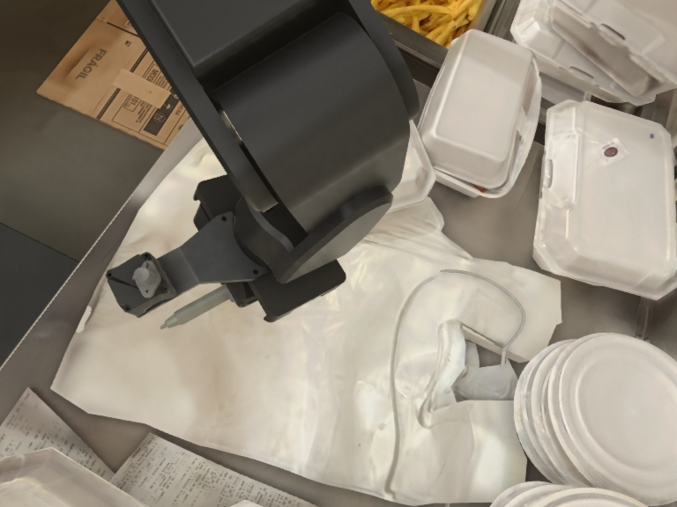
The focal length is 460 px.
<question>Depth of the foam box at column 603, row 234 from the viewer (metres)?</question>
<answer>Close to 0.472m.</answer>
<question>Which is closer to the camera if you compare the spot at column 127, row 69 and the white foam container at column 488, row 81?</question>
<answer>The white foam container at column 488, row 81 is the nearer one.</answer>
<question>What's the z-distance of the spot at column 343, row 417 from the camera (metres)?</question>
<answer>Looks like 0.418m.</answer>
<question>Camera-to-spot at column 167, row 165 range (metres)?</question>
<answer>About 0.499m.</answer>
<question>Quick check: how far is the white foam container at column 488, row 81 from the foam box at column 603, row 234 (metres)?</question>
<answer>Roughly 0.212m in a straight line.</answer>
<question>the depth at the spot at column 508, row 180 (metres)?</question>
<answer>I'd estimate 0.504m.</answer>
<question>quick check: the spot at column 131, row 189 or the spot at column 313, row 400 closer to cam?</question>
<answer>It looks like the spot at column 313, row 400 is nearer.</answer>
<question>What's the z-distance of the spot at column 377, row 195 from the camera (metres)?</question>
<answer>Its depth is about 0.224m.</answer>
